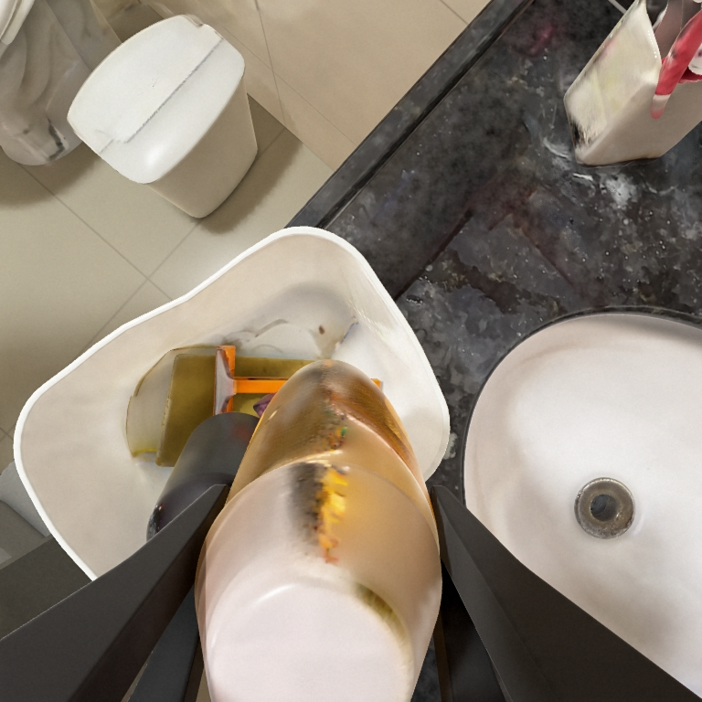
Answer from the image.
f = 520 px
Which of the white bin lid near (179, 100) and the metal sink drain near (600, 519) is the camera farther from?
The white bin lid, by depth.
Say which is nearer to the lens: the surface at (696, 351) or the surface at (38, 461).
the surface at (38, 461)
Let me know whether the surface at (53, 235) is farther from the camera than 200 cm.
No.
Depth reading at the red toothbrush near (692, 42)? Round it.
I'd estimate 23 cm.
Say the depth of the surface at (194, 391). Round it.
31 cm from the camera.
Distance of the surface at (4, 171) from the lens? Round it.
Estimated at 123 cm.
